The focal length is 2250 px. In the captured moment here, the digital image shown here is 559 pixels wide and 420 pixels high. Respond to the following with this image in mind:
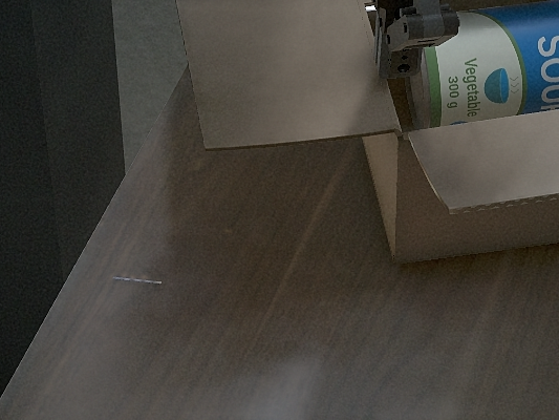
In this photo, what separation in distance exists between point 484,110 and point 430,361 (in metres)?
0.148

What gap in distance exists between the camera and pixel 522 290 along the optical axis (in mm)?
1207

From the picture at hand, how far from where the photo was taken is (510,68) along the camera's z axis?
1222 millimetres

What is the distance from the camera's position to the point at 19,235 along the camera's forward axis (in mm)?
1948

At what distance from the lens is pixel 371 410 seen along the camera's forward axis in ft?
3.797

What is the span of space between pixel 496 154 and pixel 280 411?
175mm

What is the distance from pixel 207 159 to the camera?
4.151 ft

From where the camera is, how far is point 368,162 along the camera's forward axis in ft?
4.141

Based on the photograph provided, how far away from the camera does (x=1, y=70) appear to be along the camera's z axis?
178.4 cm

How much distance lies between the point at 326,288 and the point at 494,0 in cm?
23.3

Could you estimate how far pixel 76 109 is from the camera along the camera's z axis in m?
1.882

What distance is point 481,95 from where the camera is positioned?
122.5 centimetres

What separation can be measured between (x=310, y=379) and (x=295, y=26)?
18.7 centimetres

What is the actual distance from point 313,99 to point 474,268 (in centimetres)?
13.8

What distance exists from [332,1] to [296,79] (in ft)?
0.199

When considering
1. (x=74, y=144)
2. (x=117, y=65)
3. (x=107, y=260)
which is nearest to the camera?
(x=107, y=260)

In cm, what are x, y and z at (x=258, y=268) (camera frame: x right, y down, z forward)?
(-1.1, 3.1, 121.6)

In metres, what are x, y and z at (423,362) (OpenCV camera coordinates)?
(0.075, 0.080, 1.176)

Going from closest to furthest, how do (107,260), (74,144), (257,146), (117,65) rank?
(257,146), (107,260), (74,144), (117,65)

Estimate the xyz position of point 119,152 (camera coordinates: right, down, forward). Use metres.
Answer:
(-0.145, -0.052, 2.030)

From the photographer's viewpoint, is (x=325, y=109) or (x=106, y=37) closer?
(x=325, y=109)

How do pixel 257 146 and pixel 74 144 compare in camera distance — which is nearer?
pixel 257 146

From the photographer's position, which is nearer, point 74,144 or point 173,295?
point 173,295
